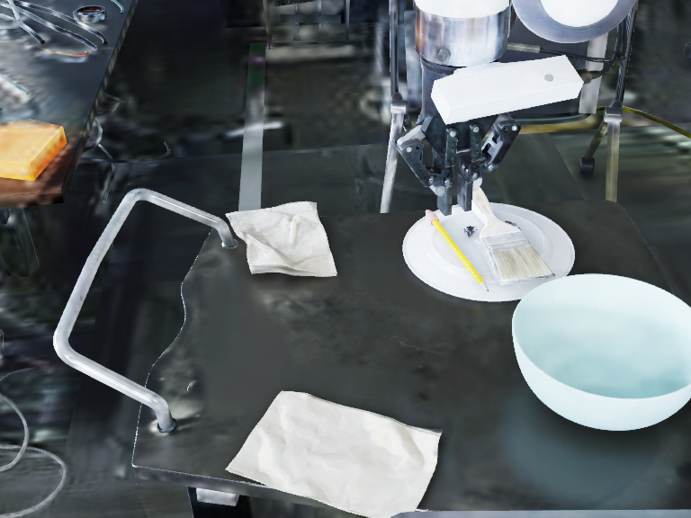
Operator: The yellow pencil at (452, 244) closer than 2000 mm to the lens? True or false?
Robot: true
Operator: Range to the surface at (679, 491) in mm? Answer in a sentence.
Robot: That's 751 mm.
Operator: depth from camera for the teal bowl at (600, 349)
I need it in mm. Tell me briefly.
Robot: Approximately 887 mm.
Operator: Give the depth of the crumpled paper towel at (284, 447) relative to the camera. I need it in mm. Tell me briefly.
Robot: 801 mm, roughly.
Operator: If I'm looking through this camera, how far away is the paint brush at (496, 241) in mm? Answer in a sentence.
Robot: It's roughly 1003 mm from the lens.
Operator: Find the depth of the surface at (105, 256). I need it in mm. Tell me briefly.
Robot: Estimated at 2290 mm.
Operator: Can you tell me which is farther away, the surface at (456, 269) or the surface at (542, 147)? Answer in a sentence.
Robot: My answer is the surface at (542, 147).
Operator: How far from the camera would you say the surface at (218, 266) is in mm? Tell me briefly.
Robot: Roughly 1032 mm from the viewpoint.
